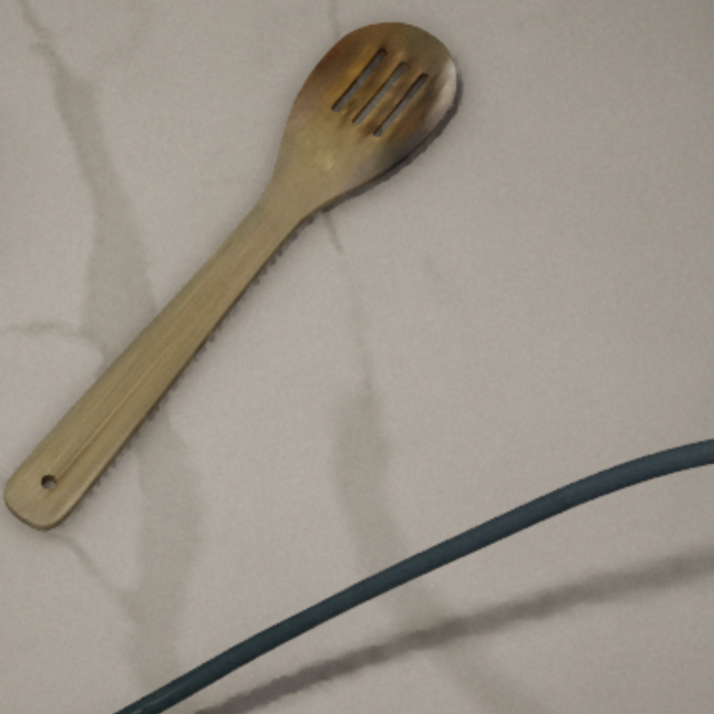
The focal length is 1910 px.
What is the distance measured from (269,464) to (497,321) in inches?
4.76

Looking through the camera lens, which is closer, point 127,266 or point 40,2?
point 127,266

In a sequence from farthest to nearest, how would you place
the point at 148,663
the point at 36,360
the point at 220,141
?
the point at 220,141 → the point at 36,360 → the point at 148,663

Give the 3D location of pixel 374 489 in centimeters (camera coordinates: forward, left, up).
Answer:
(79.1, -0.7, -5.5)

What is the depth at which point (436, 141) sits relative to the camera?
2.862ft

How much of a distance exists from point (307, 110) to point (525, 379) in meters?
0.161

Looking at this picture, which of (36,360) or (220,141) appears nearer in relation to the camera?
(36,360)

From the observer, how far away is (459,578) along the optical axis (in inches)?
30.55

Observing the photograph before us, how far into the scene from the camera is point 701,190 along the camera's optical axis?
870mm

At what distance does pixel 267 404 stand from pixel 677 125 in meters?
0.239

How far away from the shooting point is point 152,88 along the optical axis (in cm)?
87.5

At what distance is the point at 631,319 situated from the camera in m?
0.837

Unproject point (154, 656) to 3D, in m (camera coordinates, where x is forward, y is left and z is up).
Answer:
(0.752, 0.080, -0.118)

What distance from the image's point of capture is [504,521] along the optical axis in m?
0.638

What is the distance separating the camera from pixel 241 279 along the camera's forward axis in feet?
2.702

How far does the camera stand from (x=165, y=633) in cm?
75.7
